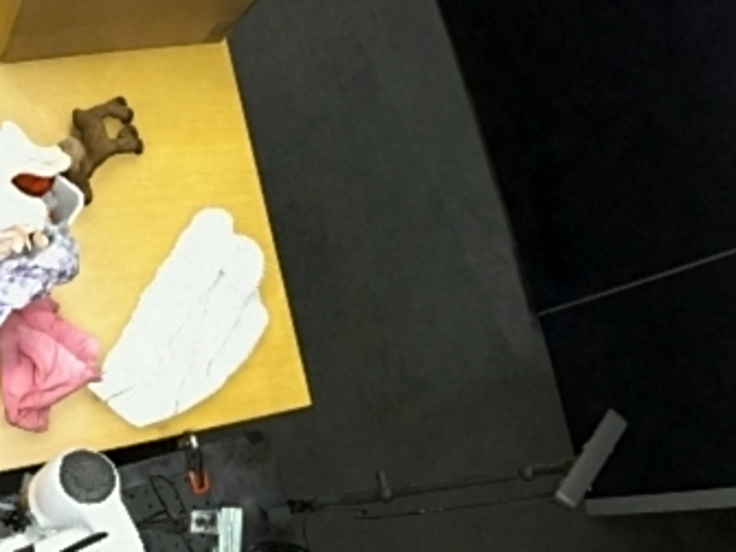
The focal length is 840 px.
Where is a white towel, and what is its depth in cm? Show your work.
Pixel: (194, 311)
Edge pixels: (131, 424), (250, 239)
Size in pixels = √((250 - 131)² + (424 - 239)²) = 220 px
True size ≈ 39.9 cm
Depth = focal length × true size / size in pixels = 840 × 39.9 / 220 = 152.3 cm
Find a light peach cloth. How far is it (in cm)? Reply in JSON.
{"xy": [1, 212], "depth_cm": 117.4}
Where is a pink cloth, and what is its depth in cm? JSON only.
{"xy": [38, 355], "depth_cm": 127.7}
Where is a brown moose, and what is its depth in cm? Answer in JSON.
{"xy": [102, 144], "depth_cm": 144.3}
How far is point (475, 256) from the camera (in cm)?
283.0
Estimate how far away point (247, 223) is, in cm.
160.4
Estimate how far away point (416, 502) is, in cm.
250.4
